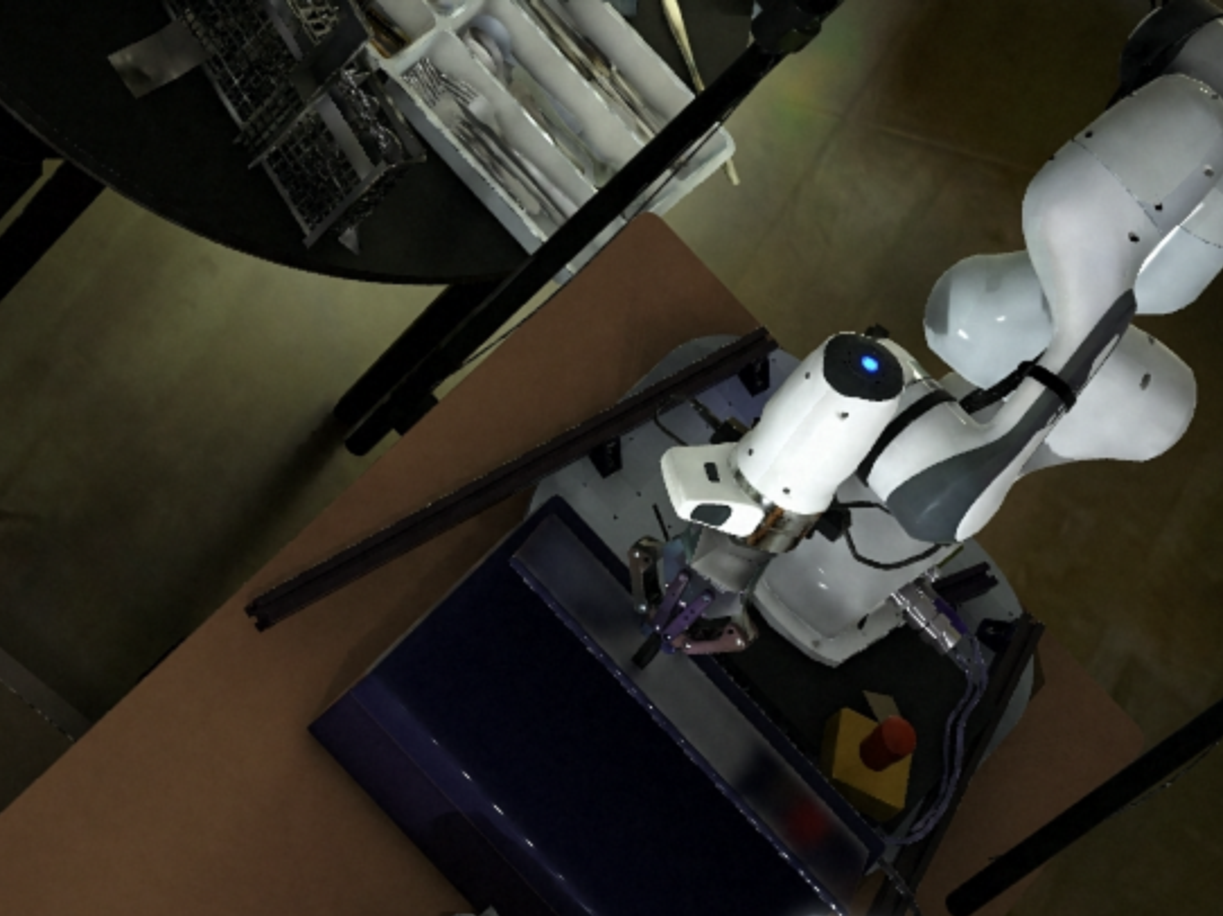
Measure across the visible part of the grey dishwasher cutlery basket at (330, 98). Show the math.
Physical size ≈ 14.2 cm
Edge pixels: (237, 125), (366, 58)
Size in pixels = √((366 − 237)² + (125 − 58)²) = 145 px
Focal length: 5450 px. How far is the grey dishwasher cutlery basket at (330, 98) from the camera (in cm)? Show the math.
Depth = focal length × physical size / size in pixels = 5450 × 14.2 / 145 = 533.7 cm
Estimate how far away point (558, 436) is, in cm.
484.7
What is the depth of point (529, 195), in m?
5.258
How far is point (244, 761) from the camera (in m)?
4.553
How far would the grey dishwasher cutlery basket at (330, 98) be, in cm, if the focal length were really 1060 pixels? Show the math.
Depth = focal length × physical size / size in pixels = 1060 × 14.2 / 145 = 103.8 cm
